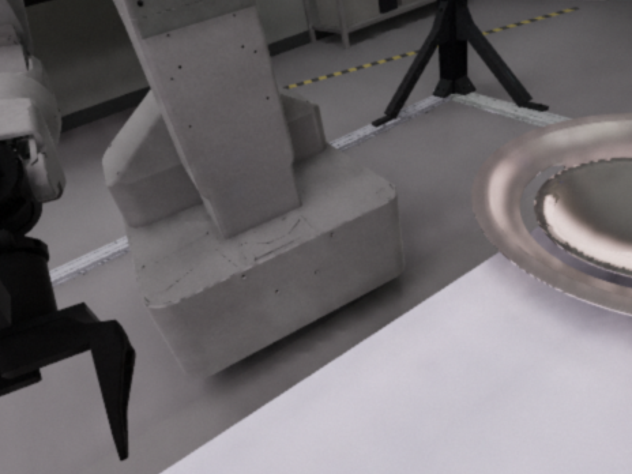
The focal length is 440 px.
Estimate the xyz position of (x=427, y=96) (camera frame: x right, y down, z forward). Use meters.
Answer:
(0.463, -0.592, 1.814)

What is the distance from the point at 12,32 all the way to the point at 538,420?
2.639ft

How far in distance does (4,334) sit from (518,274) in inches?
11.90

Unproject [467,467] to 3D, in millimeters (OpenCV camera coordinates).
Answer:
(25, 38, 76)

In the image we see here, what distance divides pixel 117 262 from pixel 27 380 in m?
1.046

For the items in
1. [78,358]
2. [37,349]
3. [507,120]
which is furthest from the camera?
[507,120]

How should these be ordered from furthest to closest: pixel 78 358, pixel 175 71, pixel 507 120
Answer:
pixel 507 120
pixel 78 358
pixel 175 71

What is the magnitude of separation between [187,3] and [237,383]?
66.8 centimetres

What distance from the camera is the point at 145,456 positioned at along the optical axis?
2.569 feet

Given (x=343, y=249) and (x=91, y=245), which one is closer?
(x=343, y=249)

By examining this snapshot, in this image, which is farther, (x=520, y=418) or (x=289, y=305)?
(x=289, y=305)

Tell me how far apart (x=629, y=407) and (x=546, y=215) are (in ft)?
0.150

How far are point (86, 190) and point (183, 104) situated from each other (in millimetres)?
1298

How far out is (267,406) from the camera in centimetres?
9.2

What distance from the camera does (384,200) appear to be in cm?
80.8

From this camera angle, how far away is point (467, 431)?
3.16 inches

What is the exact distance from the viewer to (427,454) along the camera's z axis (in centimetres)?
7.9

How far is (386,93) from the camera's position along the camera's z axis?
6.335ft

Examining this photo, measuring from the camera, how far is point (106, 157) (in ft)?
3.138

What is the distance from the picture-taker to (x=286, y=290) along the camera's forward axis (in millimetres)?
793

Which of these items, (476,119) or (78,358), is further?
(476,119)

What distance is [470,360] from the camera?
0.300 feet

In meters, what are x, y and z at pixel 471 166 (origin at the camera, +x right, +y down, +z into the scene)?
(0.467, -0.213, 1.316)
